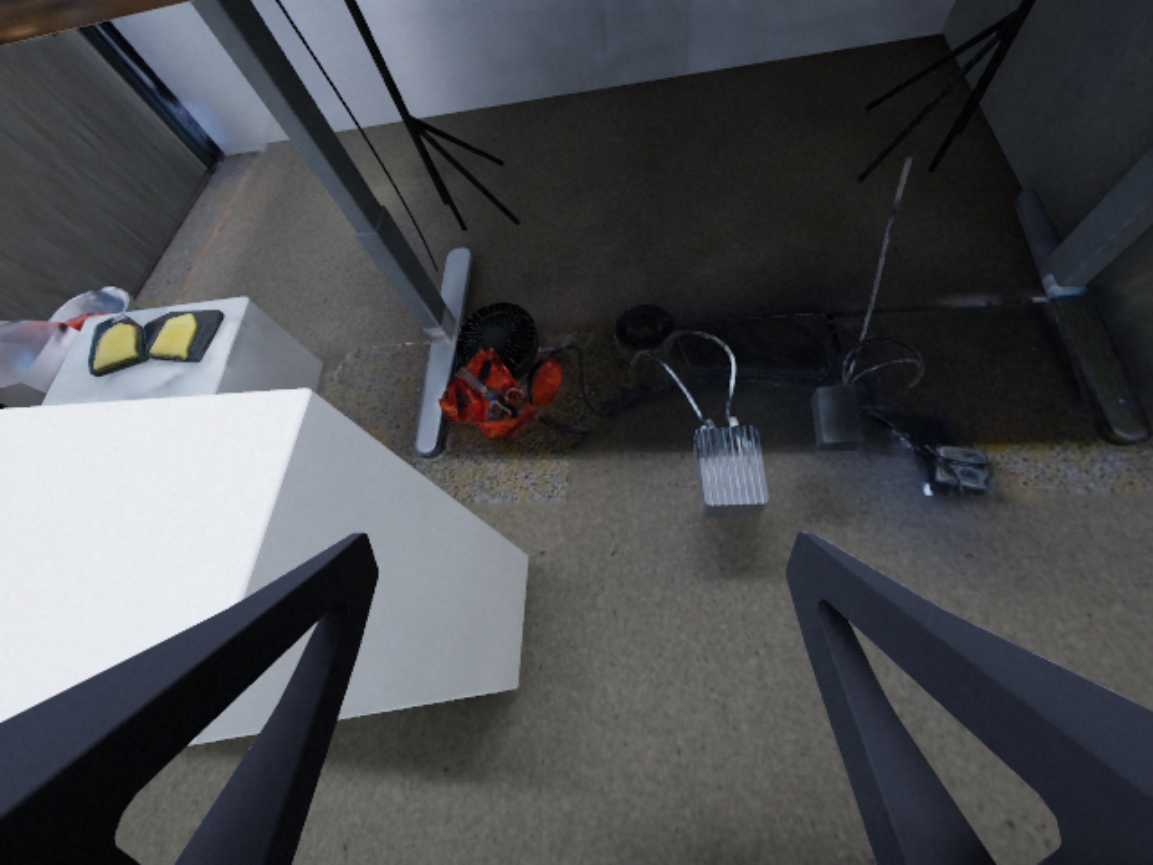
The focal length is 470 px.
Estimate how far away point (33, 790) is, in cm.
4.4
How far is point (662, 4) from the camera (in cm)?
144.5
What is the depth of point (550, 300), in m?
1.270
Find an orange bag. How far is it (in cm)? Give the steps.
Position in the image: (503, 400)
Endpoints: (459, 368), (505, 435)
Apparent size = √((505 − 459)² + (435 − 368)²) = 81 px
True size ≈ 19.0 cm
Distance = focal length × true size ÷ apparent size = 470 × 19.0 ÷ 81 = 110.2 cm
